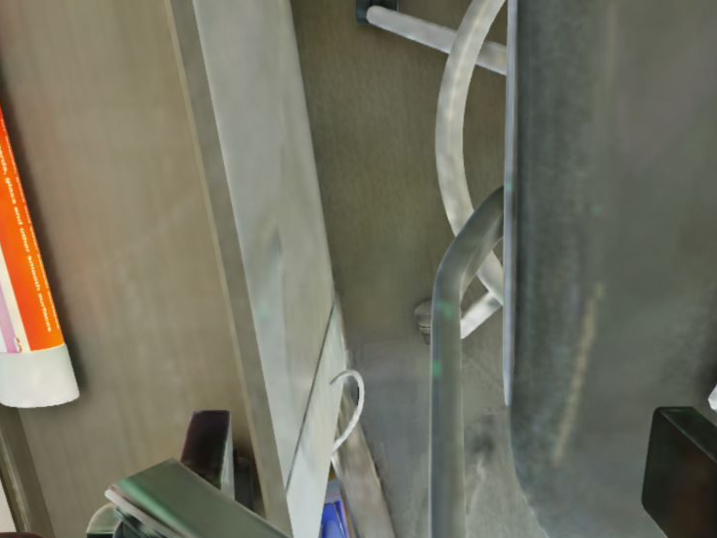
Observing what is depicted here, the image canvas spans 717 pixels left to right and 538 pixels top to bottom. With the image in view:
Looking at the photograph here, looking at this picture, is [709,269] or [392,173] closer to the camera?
[709,269]

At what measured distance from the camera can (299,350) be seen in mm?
792

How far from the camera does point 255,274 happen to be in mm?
632

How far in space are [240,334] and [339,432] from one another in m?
0.843

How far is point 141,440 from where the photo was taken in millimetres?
241

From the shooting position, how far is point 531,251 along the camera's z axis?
366 mm

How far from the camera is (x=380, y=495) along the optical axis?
47.55 inches

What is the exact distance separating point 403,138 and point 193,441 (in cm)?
98.9

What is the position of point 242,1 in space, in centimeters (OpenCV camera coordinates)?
(-10.2, -23.1, 72.4)

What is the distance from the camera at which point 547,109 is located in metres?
0.347

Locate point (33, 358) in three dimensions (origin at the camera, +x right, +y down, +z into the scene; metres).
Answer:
(-0.090, 0.025, 0.220)

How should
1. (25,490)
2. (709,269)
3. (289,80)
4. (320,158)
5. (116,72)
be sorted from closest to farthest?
(116,72)
(25,490)
(709,269)
(289,80)
(320,158)

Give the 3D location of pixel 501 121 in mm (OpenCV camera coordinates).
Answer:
(181, -187, 1090)

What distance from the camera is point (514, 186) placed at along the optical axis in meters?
0.368

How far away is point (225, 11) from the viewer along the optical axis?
2.121ft

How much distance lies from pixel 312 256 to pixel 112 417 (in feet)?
2.398

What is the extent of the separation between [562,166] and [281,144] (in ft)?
1.718

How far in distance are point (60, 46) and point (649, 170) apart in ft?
0.785

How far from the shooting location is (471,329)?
41.71 inches

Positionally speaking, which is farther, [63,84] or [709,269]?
[709,269]

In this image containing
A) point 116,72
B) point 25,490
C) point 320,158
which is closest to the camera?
point 116,72

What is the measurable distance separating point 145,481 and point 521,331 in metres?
0.294

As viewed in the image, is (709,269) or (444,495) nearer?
(444,495)
